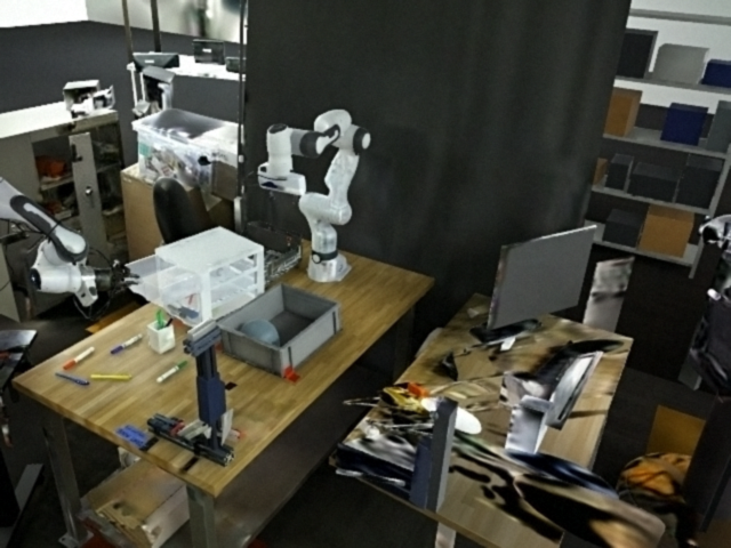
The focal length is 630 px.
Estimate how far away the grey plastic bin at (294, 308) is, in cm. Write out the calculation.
Real size ≈ 43.3 cm
Edge pixels: (236, 359), (330, 299)
Apparent size = √((330 - 236)² + (359 - 299)²) = 112 px
Depth = focal length · real size / apparent size = 630 · 43.3 / 112 = 243.6 cm
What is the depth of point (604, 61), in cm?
237.3
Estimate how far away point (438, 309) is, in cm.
309.1
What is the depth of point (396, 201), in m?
2.97
